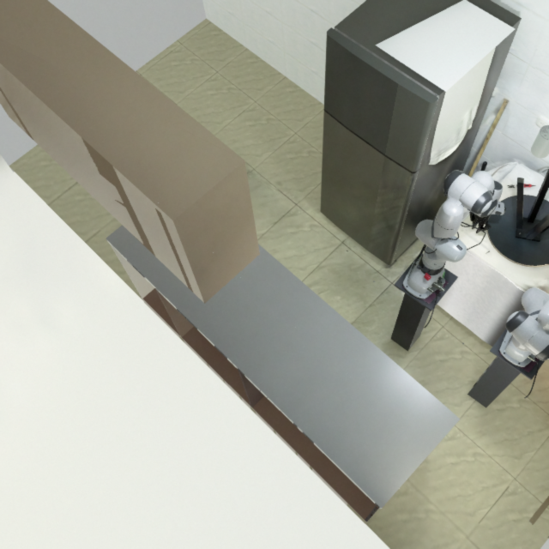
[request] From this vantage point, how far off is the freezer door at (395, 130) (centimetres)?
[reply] 304 centimetres.
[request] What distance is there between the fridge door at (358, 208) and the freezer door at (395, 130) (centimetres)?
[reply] 88 centimetres.
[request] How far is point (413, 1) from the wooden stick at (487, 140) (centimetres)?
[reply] 93 centimetres.
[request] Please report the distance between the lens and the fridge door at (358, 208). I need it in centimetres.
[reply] 387 centimetres.
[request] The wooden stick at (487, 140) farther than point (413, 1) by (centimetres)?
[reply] 55 centimetres.
